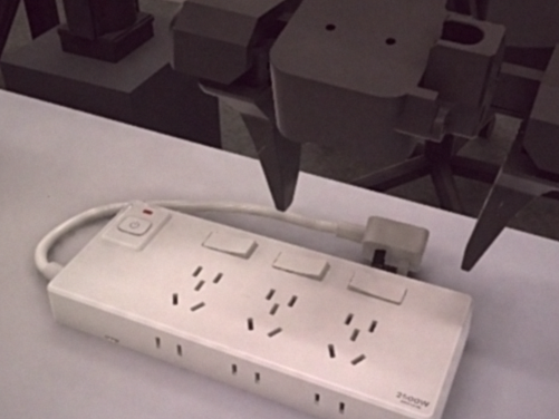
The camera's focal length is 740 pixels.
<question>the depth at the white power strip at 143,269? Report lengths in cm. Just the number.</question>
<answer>40.6</answer>
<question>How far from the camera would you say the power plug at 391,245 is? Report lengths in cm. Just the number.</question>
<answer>41.0</answer>
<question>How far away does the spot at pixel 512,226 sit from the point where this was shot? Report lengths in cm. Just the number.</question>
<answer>143.4</answer>
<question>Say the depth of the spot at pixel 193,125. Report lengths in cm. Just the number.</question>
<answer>72.7</answer>
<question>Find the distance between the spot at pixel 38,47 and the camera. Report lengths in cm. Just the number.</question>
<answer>68.1</answer>
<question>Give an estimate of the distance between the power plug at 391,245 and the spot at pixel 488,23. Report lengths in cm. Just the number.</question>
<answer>20.8</answer>
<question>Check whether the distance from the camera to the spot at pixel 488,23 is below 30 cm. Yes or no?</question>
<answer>Yes</answer>
